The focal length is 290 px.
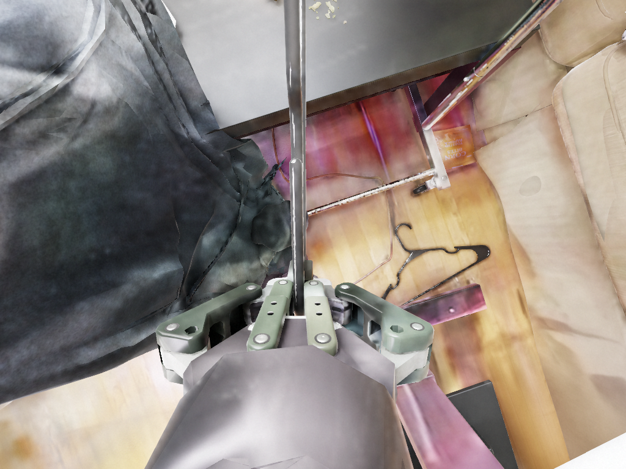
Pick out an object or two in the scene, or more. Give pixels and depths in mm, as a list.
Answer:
- clothes rack [492,56]: 476 mm
- hanger [483,254]: 910 mm

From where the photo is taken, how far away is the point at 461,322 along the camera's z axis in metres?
0.916

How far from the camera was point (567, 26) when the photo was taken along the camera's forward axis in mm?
523

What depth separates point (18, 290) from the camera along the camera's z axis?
0.244 m

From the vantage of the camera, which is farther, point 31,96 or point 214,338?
point 31,96

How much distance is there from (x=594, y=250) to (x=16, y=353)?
0.939 meters

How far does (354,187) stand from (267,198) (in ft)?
0.929

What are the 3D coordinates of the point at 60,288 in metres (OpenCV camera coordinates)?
(-0.240, 0.051, 0.274)

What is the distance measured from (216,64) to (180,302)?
42.0 cm

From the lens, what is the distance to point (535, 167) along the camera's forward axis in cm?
72.6

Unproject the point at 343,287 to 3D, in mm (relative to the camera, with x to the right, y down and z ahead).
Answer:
(17, 30, 166)

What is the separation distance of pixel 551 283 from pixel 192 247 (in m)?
0.911

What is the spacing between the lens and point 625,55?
0.470m

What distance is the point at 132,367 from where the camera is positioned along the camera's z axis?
3.053ft

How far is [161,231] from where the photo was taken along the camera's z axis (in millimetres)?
445

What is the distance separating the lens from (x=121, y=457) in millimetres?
931

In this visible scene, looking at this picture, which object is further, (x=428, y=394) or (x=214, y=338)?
(x=428, y=394)

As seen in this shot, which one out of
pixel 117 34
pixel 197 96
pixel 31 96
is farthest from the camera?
pixel 197 96
